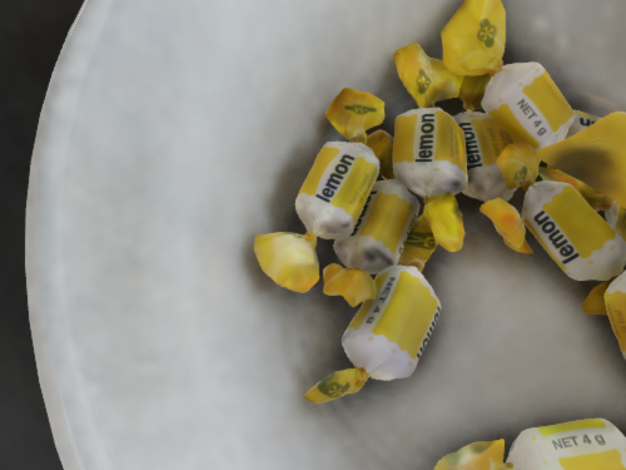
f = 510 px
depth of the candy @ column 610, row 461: 0.097 m
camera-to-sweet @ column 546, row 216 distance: 0.119 m
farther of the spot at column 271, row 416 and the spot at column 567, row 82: the spot at column 567, row 82
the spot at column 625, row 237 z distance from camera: 0.118 m
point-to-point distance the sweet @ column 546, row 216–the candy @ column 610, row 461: 0.052 m
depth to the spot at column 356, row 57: 0.125 m
